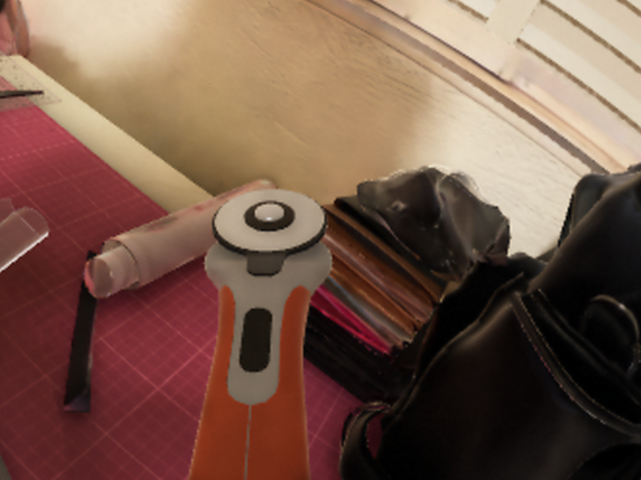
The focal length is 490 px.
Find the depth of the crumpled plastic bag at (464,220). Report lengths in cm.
30.9
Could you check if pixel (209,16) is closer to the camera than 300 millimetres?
No
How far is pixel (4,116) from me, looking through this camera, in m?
0.417
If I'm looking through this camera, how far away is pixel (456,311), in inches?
12.6
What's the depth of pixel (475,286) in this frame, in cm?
31.7
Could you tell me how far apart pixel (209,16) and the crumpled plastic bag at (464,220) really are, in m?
0.367
